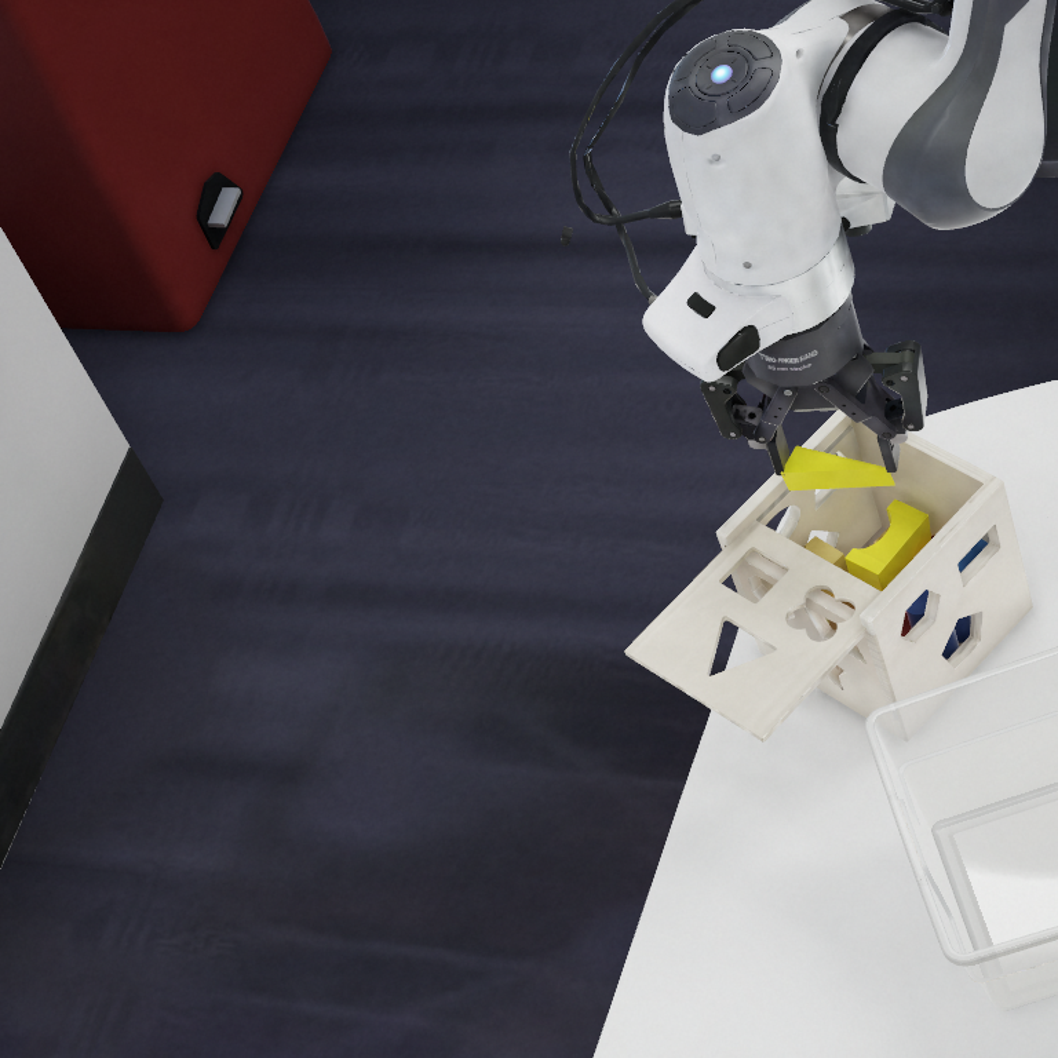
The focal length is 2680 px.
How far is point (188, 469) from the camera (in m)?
3.305
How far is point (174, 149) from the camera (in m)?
3.399
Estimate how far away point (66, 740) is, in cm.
308.2
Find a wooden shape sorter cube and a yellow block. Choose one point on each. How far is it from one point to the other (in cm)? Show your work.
Wooden shape sorter cube: pixel (747, 693), depth ≈ 175.0 cm
Yellow block: pixel (839, 469), depth ≈ 176.8 cm
Gap across the image ≈ 16.0 cm
Depth gap = 176.8 − 175.0 = 1.8 cm
Total distance = √(gap across the image² + depth gap²) = √(16.0² + 1.8²) = 16.1 cm
